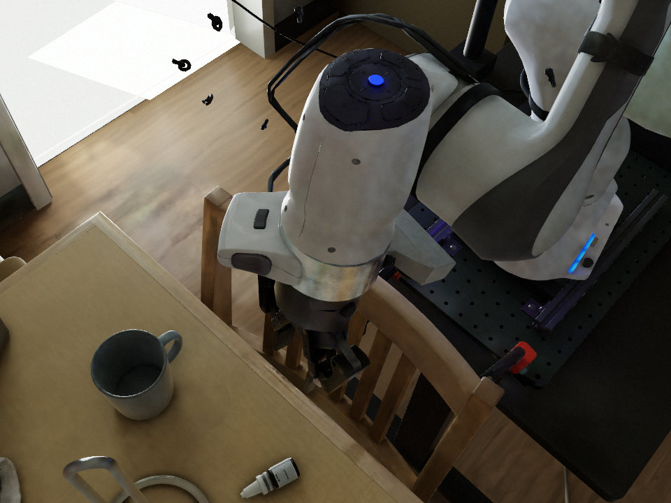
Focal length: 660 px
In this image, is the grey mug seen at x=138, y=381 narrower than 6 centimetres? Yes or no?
no
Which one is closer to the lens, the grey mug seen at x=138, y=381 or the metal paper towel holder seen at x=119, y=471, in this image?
the metal paper towel holder
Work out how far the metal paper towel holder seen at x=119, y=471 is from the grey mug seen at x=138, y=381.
34.2 centimetres
